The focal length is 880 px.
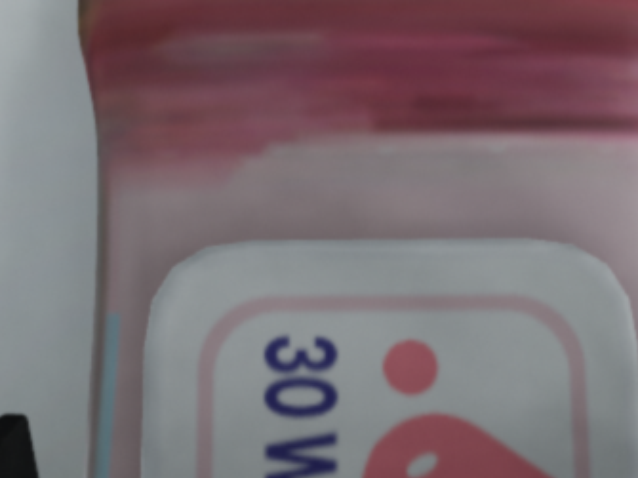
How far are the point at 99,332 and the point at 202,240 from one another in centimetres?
2.1

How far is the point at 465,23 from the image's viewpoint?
137 mm

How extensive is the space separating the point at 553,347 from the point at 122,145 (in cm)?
6.9

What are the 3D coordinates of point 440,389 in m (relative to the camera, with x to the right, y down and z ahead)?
(0.017, 0.020, 0.125)

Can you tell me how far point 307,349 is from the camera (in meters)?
0.125

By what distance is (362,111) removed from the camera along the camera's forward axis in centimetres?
13.0

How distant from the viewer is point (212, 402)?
0.125m

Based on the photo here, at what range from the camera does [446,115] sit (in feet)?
0.425

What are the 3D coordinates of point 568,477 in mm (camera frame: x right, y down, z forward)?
(34, 32, 125)

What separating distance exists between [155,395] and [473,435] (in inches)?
1.73

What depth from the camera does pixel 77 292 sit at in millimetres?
148

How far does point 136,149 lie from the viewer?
13.2 centimetres

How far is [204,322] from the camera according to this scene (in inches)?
4.95

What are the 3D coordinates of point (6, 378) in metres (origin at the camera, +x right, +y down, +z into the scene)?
(-0.049, 0.021, 0.144)

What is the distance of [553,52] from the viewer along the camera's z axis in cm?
13.4
